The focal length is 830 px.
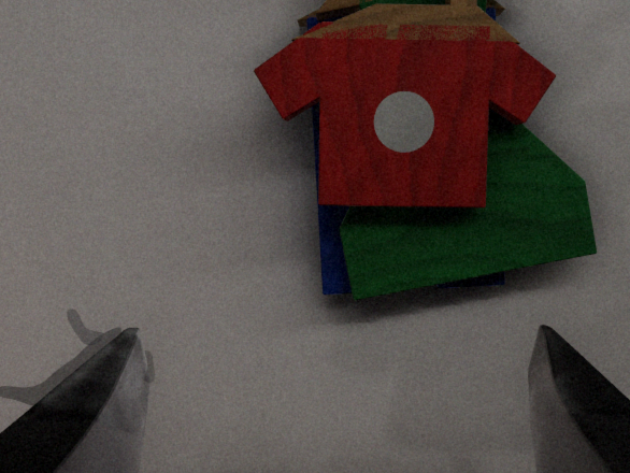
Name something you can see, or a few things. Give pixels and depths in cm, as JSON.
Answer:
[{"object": "red toy", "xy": [382, 87], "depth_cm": 13.7}]

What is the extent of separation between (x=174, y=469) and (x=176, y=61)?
0.261 ft

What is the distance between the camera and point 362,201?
0.139 meters

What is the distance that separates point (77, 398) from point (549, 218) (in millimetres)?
87

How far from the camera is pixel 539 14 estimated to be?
6.16 inches

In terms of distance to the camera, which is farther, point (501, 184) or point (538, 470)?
point (501, 184)

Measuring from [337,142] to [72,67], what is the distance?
0.057 m

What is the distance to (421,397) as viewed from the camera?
163mm

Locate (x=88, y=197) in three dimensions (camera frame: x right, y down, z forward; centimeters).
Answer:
(-4.3, -0.7, 16.2)

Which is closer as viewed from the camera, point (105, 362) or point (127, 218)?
point (105, 362)

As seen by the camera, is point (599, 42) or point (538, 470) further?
point (599, 42)

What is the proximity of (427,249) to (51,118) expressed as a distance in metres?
0.076

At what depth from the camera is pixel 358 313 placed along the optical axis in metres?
0.162

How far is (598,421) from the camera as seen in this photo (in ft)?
0.289

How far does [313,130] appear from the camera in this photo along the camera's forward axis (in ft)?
0.500

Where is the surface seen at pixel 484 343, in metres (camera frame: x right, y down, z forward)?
(0.033, 0.021, 0.162)

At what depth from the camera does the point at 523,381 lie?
6.37 inches

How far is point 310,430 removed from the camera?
16.4cm
